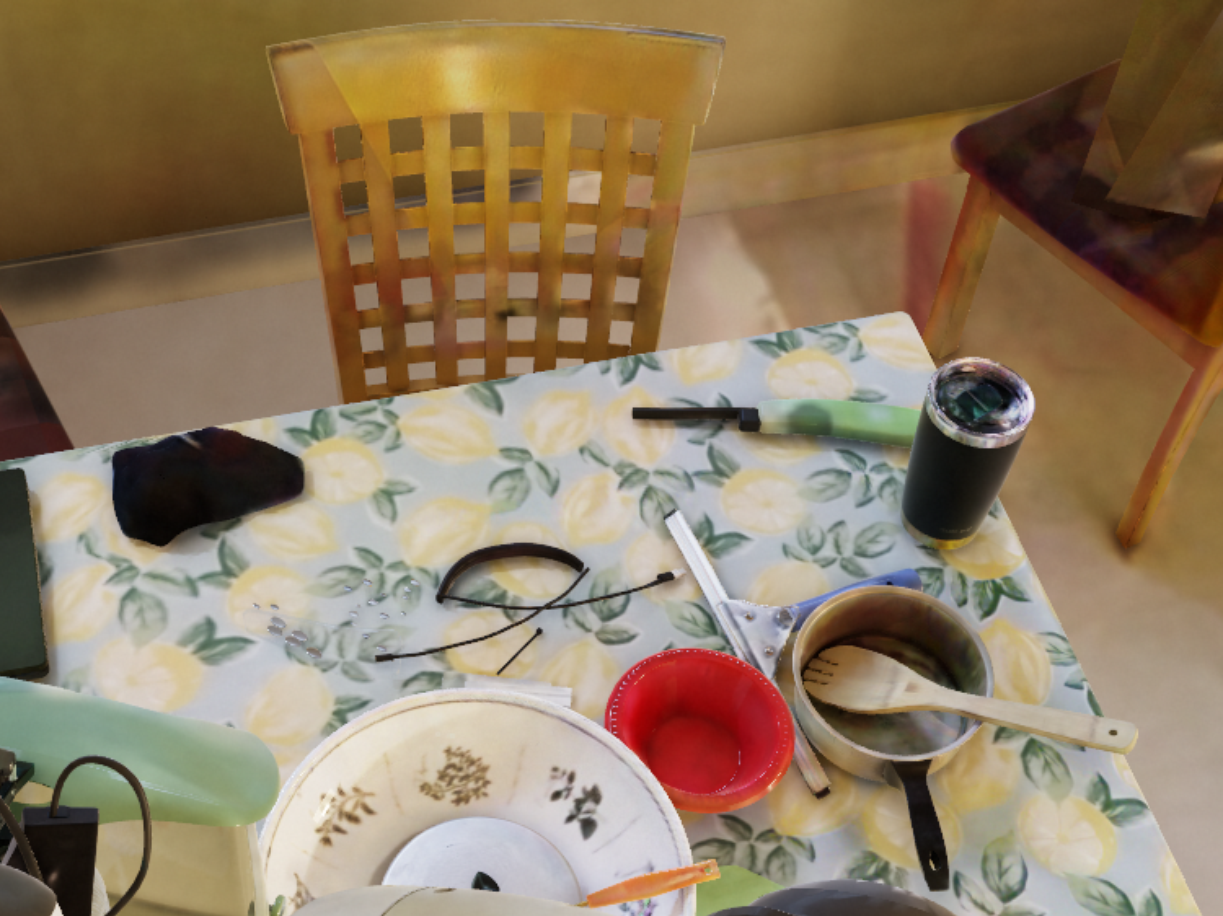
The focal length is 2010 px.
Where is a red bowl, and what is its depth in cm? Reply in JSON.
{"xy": [728, 719], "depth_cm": 166.1}
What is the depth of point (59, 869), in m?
0.992
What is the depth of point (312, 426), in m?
1.853
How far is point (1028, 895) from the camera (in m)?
1.578
